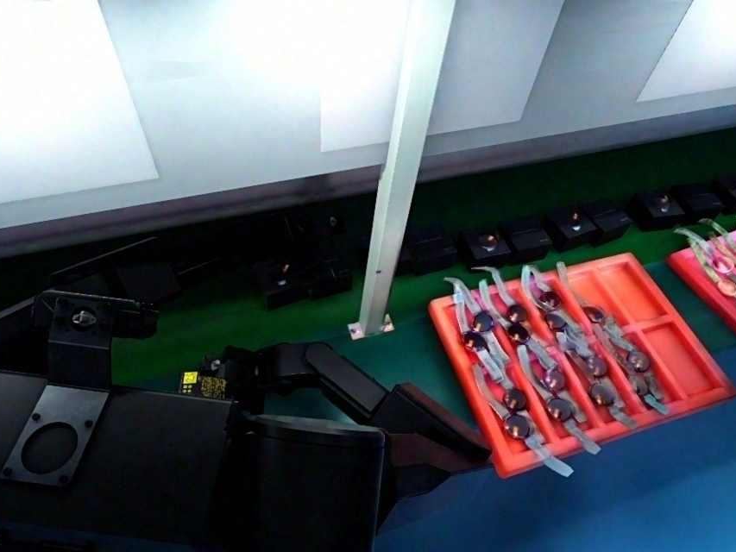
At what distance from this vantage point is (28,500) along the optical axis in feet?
1.179

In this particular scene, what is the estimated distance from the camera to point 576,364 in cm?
102.6

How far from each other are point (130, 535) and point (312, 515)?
129 millimetres

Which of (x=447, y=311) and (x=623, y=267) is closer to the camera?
(x=447, y=311)

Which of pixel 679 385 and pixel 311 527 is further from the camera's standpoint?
pixel 679 385

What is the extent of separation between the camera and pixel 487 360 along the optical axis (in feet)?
3.295

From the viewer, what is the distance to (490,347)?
1.035 m

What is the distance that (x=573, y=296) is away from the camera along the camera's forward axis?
112.5 centimetres

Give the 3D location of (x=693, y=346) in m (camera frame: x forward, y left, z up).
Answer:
(1.067, -0.690, -0.149)

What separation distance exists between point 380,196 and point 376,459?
0.440 m

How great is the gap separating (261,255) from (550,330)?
64.1cm

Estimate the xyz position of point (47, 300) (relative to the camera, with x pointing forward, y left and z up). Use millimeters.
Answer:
(409, 265, -20)

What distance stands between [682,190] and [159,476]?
1420 millimetres

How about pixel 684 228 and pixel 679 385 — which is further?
pixel 684 228

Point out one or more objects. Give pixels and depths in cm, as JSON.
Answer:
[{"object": "grey strap watch", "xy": [513, 334], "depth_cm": 105.4}, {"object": "white post", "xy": [424, 25], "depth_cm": 53.3}]

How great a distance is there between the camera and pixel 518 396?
3.192ft

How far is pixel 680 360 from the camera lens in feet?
3.502

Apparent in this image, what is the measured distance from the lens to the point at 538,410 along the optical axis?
95.3 cm
